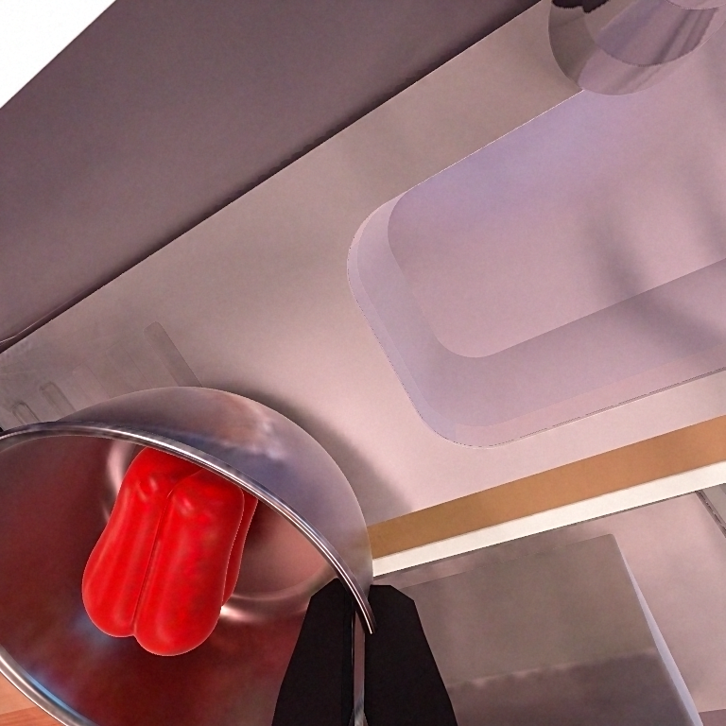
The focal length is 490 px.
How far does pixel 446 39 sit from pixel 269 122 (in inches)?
1.70

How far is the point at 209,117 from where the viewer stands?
0.071 m

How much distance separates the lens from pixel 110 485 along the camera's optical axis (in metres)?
0.168

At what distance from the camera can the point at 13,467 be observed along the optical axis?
13.2 centimetres

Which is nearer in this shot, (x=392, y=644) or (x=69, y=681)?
(x=392, y=644)

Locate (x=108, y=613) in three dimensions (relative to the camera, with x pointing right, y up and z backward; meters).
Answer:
(-0.068, -0.067, -0.131)

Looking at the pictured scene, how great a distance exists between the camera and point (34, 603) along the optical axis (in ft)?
0.493

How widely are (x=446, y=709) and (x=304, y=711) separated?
26mm

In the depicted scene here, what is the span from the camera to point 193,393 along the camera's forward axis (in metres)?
0.128

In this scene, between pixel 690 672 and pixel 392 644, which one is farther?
pixel 690 672

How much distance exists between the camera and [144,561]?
0.420 ft

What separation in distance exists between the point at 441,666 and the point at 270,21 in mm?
576

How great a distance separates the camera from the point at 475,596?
0.561m

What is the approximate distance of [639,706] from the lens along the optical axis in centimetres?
44.2

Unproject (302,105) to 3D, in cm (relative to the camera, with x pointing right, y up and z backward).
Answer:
(-1.1, 4.8, -9.1)

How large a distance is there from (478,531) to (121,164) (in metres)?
0.263

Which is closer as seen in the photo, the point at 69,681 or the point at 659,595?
the point at 69,681
